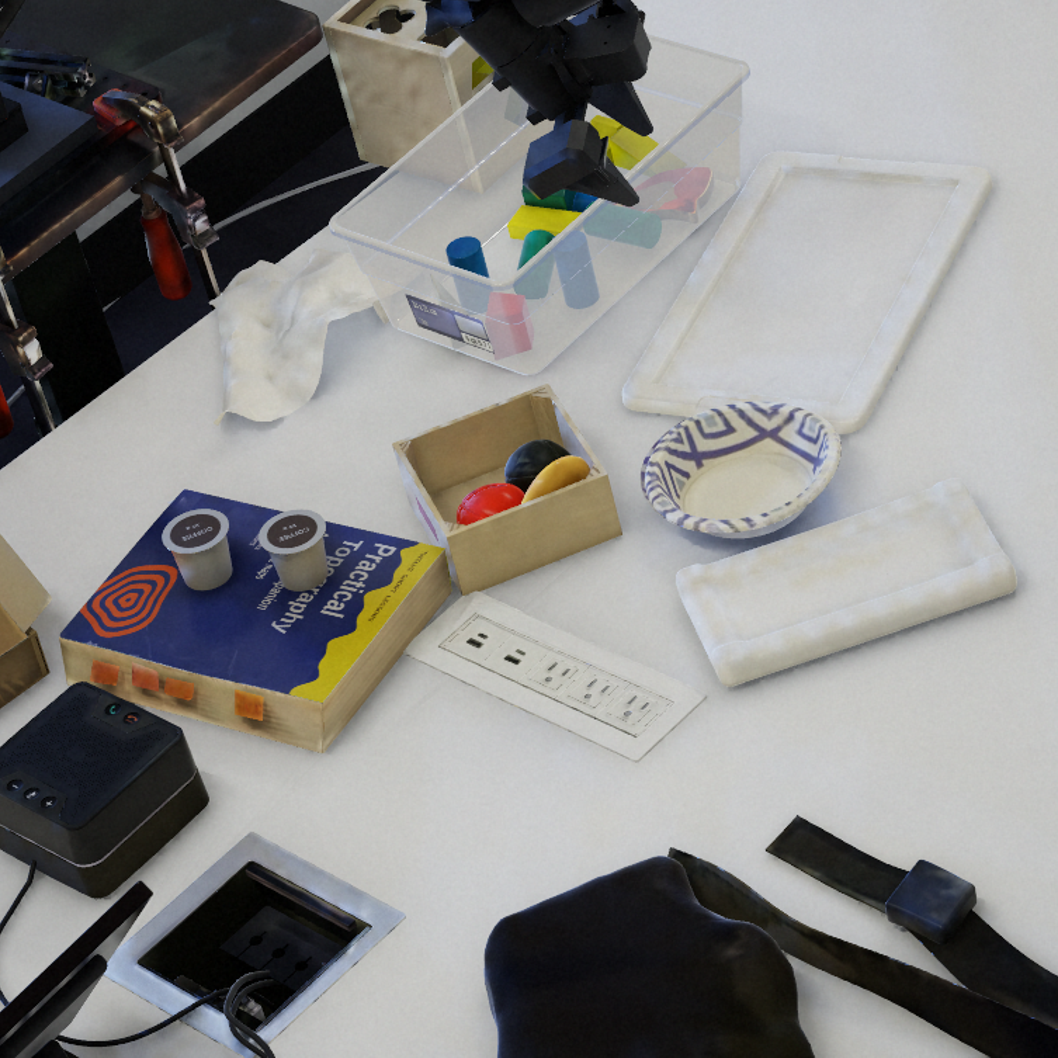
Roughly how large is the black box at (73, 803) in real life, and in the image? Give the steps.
True size ≈ 15.1 cm
Endpoints: (14, 856), (167, 720)
Apparent size = sqrt((167 - 14)^2 + (856 - 720)^2) = 205 px
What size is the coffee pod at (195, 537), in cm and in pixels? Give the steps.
True size ≈ 6.1 cm
Endpoints: (193, 510), (199, 589)
Apparent size = sqrt((199 - 193)^2 + (589 - 510)^2) = 79 px
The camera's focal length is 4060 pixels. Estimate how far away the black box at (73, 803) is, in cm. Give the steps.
Depth = focal length * true size / apparent size = 4060 * 15.1 / 205 = 299.1 cm
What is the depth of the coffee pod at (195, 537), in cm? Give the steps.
Depth = focal length * true size / apparent size = 4060 * 6.1 / 79 = 313.5 cm
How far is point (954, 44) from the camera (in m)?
3.490
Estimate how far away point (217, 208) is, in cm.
486.3
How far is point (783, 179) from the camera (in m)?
3.383
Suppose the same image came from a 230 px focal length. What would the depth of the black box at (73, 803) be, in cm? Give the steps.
Depth = focal length * true size / apparent size = 230 * 15.1 / 205 = 16.9 cm
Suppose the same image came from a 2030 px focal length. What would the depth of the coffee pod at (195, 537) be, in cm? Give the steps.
Depth = focal length * true size / apparent size = 2030 * 6.1 / 79 = 156.7 cm
